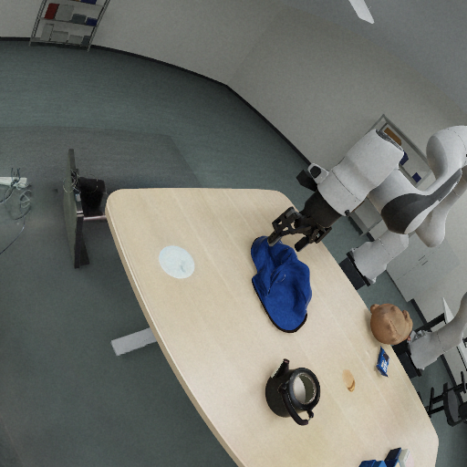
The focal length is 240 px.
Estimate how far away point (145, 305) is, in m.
0.349
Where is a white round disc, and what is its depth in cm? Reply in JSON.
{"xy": [171, 259], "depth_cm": 43.4}
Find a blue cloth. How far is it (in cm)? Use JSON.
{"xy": [291, 277], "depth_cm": 50.9}
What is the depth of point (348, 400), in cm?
42.1
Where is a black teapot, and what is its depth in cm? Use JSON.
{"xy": [285, 385], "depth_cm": 30.6}
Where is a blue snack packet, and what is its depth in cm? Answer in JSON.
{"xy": [383, 358], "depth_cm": 56.5}
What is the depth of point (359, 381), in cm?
48.1
